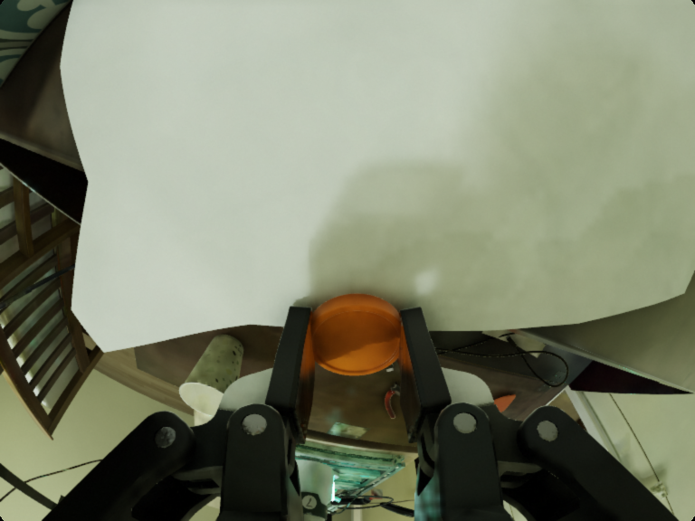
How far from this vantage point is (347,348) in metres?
0.09

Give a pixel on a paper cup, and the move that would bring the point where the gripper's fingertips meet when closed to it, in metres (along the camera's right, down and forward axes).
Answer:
(222, 370), offset (-0.181, 0.134, 0.282)

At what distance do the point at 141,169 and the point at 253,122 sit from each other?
3.7 cm

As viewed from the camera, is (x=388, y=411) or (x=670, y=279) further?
(x=388, y=411)

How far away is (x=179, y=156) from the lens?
6.7cm

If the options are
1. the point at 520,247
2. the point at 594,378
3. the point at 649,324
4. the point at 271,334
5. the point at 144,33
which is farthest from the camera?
the point at 594,378

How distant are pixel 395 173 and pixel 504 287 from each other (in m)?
0.05

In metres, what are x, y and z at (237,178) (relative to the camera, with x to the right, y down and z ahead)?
(-0.028, -0.021, 0.071)

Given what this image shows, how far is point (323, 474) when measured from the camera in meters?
0.59

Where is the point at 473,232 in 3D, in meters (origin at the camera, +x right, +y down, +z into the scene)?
(0.036, -0.008, 0.079)

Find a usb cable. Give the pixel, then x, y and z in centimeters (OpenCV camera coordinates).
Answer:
(446, 351), at (15.5, 14.2, 43.3)

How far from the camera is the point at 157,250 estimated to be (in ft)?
0.26

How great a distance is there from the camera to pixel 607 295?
0.09 meters

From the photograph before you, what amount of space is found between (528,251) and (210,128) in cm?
9.7

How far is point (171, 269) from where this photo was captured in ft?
0.28

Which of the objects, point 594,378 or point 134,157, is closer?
point 134,157

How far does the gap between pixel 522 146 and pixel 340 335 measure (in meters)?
0.08

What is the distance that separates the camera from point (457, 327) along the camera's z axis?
0.314 feet

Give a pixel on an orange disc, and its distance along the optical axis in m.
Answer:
[353, 326], 0.088 m

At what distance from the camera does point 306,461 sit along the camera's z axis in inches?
23.52
